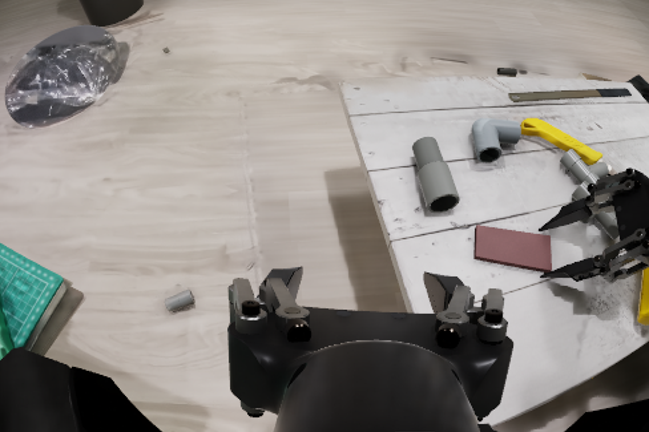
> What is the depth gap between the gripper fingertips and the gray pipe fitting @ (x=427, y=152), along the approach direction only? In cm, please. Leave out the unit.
17.7
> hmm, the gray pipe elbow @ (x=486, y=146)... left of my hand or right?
right
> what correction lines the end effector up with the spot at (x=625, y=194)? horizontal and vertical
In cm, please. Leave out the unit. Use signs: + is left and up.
(-24.4, 3.6)
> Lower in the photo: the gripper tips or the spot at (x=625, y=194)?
The gripper tips.
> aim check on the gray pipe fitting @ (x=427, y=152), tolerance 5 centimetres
No.
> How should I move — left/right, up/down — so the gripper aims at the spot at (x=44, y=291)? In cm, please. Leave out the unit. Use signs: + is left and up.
(31.2, -6.1)
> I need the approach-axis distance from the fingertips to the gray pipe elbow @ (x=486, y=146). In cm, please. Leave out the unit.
19.2
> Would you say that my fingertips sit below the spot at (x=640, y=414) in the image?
No.
